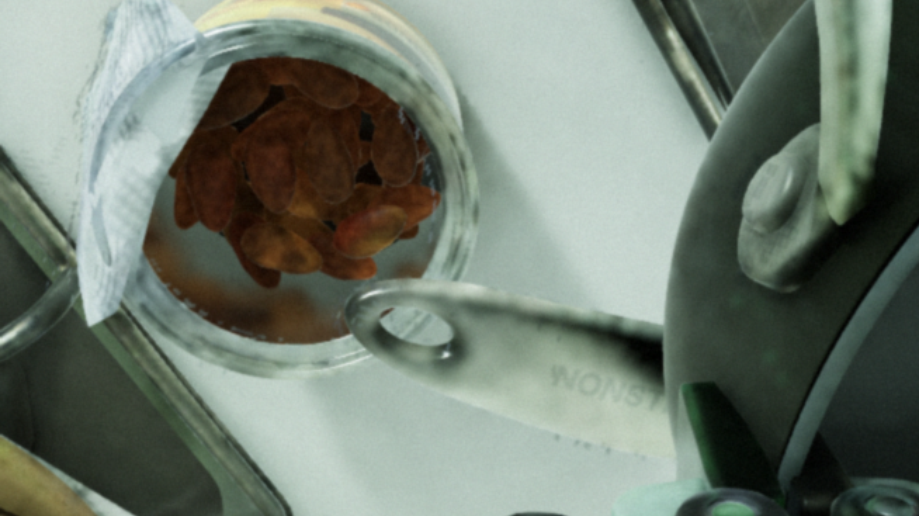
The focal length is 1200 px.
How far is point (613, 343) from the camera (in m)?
0.237
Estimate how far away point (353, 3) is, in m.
0.295
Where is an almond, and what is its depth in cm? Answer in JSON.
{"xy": [262, 239], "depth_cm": 30.3}
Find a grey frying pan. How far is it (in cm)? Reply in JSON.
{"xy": [595, 381], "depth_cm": 23.9}
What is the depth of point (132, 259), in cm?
27.3
